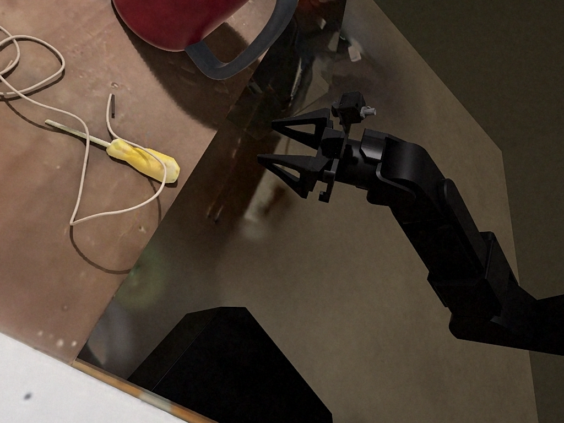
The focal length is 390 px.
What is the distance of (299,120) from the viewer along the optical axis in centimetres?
50.9

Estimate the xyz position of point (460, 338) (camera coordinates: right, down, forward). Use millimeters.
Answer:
(297, 212, 654)

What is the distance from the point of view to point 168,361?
103.1 cm

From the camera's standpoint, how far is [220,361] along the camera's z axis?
108.8cm

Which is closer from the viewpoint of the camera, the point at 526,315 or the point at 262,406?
the point at 526,315

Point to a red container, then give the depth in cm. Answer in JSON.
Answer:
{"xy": [179, 31], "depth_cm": 45.1}

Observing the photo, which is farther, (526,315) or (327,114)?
(526,315)

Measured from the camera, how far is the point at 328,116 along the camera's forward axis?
0.510 meters

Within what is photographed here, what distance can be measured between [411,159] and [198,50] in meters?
0.297

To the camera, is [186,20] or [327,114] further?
[327,114]

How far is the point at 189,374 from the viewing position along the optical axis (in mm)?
1020

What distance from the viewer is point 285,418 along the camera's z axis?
1174mm

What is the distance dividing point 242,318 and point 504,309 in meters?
0.759

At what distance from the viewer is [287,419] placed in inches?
46.41

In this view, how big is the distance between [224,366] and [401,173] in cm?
84.6

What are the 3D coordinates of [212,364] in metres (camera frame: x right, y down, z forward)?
(-0.190, 0.417, 1.069)

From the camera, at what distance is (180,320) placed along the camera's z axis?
1.261 meters

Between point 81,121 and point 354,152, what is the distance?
29.8 cm
